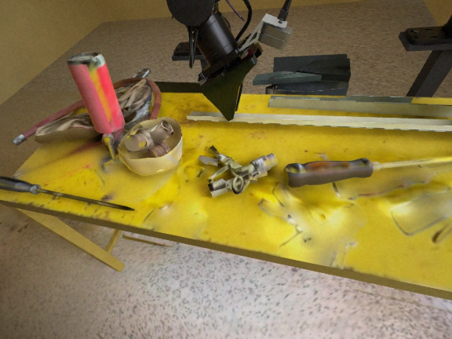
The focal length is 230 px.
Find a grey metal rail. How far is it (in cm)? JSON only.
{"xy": [333, 104], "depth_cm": 45.0}
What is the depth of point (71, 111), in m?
0.599
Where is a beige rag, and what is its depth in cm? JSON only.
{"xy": [71, 129], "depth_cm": 47.6}
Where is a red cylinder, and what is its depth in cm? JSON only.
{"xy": [109, 116], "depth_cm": 43.1}
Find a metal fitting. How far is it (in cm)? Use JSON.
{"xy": [263, 165], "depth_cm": 37.5}
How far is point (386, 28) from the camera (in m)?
1.670
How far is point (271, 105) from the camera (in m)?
0.492
